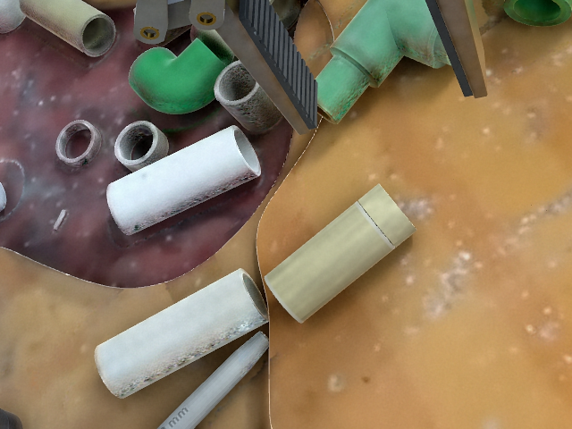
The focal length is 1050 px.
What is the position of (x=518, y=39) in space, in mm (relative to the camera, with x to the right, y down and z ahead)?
(99, -74, 445)

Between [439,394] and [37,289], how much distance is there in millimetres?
213

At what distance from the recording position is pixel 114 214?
491mm

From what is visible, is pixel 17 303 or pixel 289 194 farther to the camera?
pixel 17 303

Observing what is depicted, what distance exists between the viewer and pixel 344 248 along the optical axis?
0.41 metres

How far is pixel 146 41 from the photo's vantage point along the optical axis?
32.9cm

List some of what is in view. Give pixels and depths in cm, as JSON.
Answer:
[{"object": "white pipe", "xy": [211, 305], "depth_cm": 43.6}, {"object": "green elbow", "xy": [201, 70], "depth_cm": 50.2}, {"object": "grey pipe ring", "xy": [133, 137], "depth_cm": 52.9}, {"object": "beige pipe", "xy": [70, 17], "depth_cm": 55.5}]

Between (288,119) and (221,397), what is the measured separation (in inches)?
5.27

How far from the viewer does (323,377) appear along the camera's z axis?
0.42m

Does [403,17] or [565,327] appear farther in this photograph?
[403,17]

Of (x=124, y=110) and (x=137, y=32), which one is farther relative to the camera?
(x=124, y=110)

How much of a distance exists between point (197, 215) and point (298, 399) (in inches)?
4.59

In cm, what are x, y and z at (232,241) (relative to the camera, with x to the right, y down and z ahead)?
(-2.4, 1.2, 47.3)

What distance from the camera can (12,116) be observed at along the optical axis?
0.58 meters

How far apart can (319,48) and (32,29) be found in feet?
0.63

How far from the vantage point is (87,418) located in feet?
1.54

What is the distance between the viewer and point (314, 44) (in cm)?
49.8

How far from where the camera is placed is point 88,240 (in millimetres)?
522
